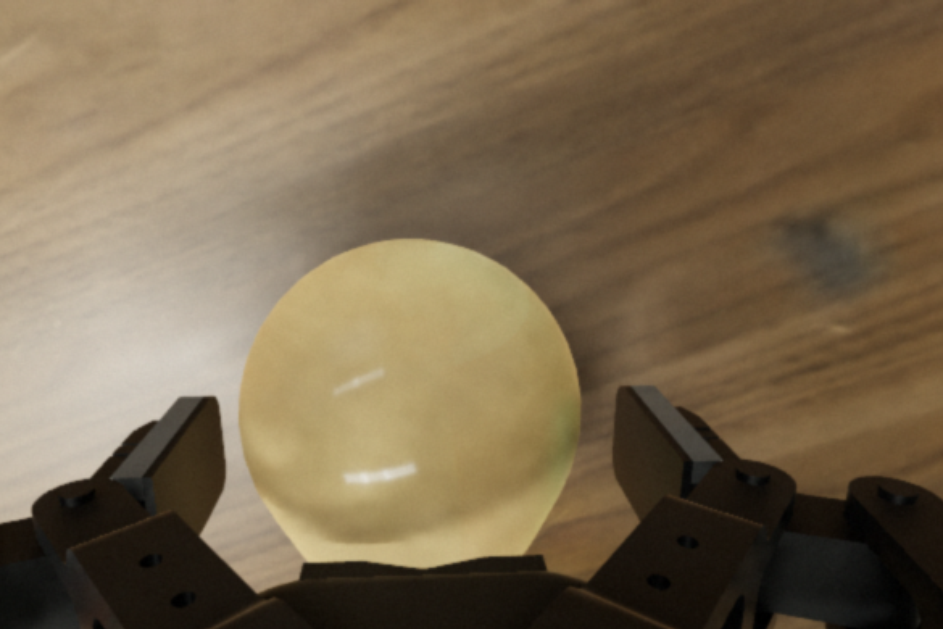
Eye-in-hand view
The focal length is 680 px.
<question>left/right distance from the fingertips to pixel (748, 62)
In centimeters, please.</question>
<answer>Right by 8 cm</answer>
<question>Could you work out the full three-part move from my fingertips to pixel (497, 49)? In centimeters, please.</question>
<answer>Right by 2 cm, up by 8 cm and forward by 3 cm</answer>
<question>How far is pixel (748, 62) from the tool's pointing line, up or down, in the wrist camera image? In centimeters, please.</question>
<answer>Up by 8 cm</answer>
